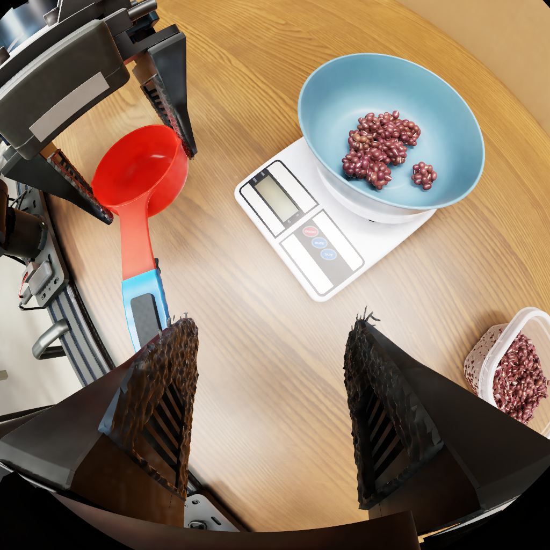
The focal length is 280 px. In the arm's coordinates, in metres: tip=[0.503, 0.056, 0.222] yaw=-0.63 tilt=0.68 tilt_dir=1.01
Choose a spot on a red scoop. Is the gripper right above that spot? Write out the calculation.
Red scoop: at (137, 189)
Going straight down, the gripper lands at: (289, 316)
Offset right in the picture ≈ -0.100 m
Offset up in the picture ≈ 0.092 m
Picture right, in the arm's axes = (cos(yaw), sin(yaw)) = (cos(-0.63), sin(-0.63)) = (0.808, -0.589)
Picture up, in the arm's axes = (-sin(yaw), cos(yaw)) = (0.589, 0.808)
Move = offset right × picture right + offset up × picture up = -0.100 × (0.808, -0.589) + 0.092 × (0.589, 0.808) = (-0.027, 0.133) m
Target = tip + move = (0.503, 0.056) + (-0.027, 0.133) = (0.476, 0.189) m
Length of the move = √((-0.027)² + 0.133²) = 0.136 m
Lined up (within 0.02 m)? 0.136 ≥ 0.02, so no
